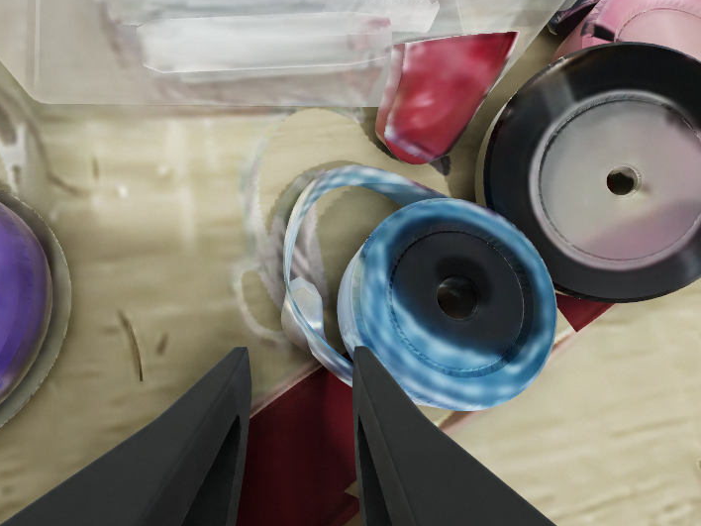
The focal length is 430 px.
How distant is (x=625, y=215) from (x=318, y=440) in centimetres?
10.3

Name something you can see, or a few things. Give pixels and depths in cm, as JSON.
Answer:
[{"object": "black ribbon roll", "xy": [661, 149], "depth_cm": 12.4}, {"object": "blue checked ribbon roll", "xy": [482, 299], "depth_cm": 10.9}, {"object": "red ribbon offcut", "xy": [448, 84], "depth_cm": 11.4}]

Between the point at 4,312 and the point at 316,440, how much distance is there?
0.080 meters

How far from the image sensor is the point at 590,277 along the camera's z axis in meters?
0.126

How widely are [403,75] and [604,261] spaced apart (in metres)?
0.075

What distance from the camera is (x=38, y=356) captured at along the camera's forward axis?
0.105 m

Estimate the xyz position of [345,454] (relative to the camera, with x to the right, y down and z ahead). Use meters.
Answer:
(-0.002, 0.050, 0.114)

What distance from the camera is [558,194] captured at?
0.412 feet

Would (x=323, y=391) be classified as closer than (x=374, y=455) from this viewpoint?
No

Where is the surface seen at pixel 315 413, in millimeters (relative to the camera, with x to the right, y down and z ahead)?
(-10, 40, 116)

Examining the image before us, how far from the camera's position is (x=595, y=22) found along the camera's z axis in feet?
0.473

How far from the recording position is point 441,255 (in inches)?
4.34

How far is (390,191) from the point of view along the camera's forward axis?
0.135 metres

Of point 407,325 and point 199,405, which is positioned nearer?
point 199,405

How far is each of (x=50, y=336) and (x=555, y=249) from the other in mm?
138

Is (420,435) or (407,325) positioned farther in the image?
(407,325)

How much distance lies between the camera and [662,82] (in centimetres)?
12.4

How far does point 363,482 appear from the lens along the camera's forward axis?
0.083 metres
